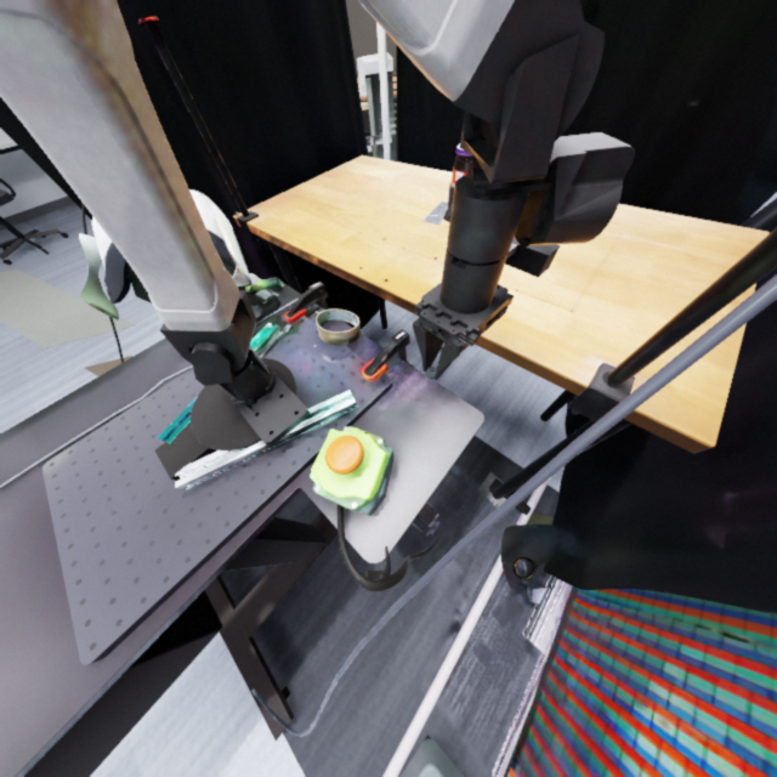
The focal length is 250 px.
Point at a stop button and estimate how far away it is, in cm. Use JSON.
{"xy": [367, 458], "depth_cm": 28.7}
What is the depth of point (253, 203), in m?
0.861
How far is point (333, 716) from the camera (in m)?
0.777
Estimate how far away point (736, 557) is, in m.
0.386
